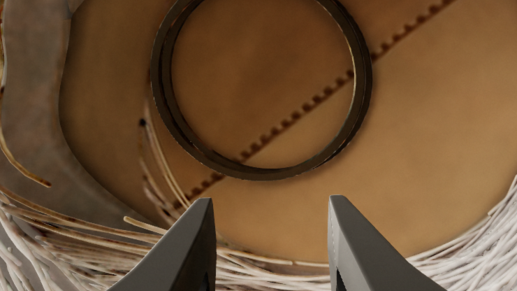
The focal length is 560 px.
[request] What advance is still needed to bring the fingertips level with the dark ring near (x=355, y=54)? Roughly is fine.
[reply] Approx. 0.12 metres
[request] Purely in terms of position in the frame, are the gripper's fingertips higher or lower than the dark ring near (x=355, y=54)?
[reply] Lower
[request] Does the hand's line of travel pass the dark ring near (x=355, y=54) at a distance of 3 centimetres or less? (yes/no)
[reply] No
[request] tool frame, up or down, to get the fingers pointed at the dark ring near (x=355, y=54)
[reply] Down
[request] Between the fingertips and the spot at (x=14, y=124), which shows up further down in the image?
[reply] The fingertips
